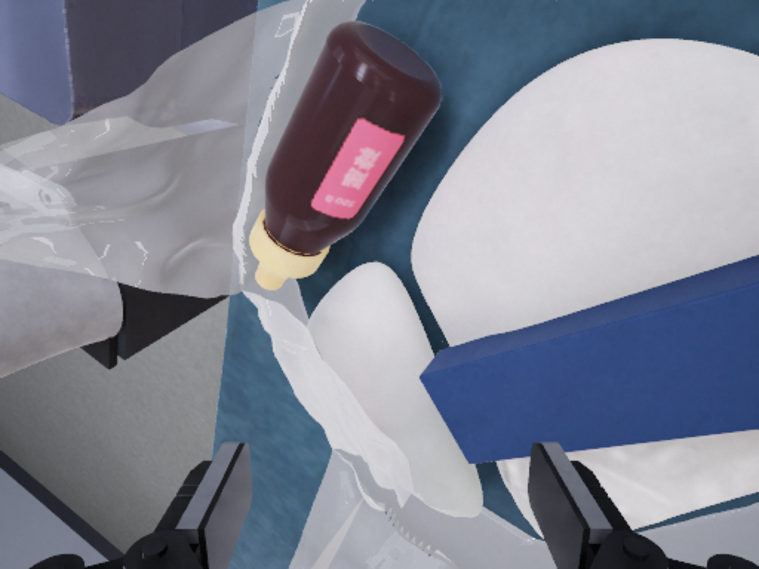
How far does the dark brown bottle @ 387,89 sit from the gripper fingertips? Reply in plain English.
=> The gap from the gripper tips to the dark brown bottle @ 387,89 is around 135 millimetres.
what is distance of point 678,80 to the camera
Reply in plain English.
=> The estimated depth of point 678,80 from the camera is 162 millimetres.
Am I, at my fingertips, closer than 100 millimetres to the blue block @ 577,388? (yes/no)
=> yes
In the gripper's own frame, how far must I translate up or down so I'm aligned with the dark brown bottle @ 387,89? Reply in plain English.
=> The up/down move of the end effector in its own frame that lines it up with the dark brown bottle @ 387,89 is 118 millimetres up.
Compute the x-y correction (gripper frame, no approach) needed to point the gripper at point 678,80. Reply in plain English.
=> In the gripper's frame, pointing the fingers straight at point 678,80 calls for a shift of 98 millimetres to the right and 117 millimetres up.
